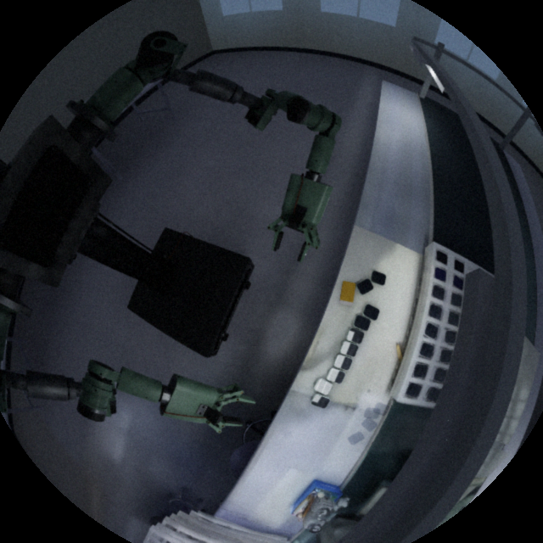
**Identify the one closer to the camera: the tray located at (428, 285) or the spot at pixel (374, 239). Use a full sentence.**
Between the tray located at (428, 285) and the spot at pixel (374, 239), the one closer to the camera is the tray located at (428, 285).

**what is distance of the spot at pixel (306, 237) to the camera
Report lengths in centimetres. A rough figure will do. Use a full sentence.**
The spot at pixel (306, 237) has a depth from the camera of 48 cm.

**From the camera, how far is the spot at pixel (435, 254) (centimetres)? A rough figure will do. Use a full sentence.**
The spot at pixel (435, 254) sits 49 cm from the camera.

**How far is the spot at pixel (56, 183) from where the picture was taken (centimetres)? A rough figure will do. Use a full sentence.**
The z-distance from the camera to the spot at pixel (56, 183) is 21 cm.

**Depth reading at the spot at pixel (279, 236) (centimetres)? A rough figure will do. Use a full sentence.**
The depth of the spot at pixel (279, 236) is 51 cm.

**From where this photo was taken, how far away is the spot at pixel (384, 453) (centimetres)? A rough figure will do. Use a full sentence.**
As far as I can tell, the spot at pixel (384, 453) is 39 cm from the camera.

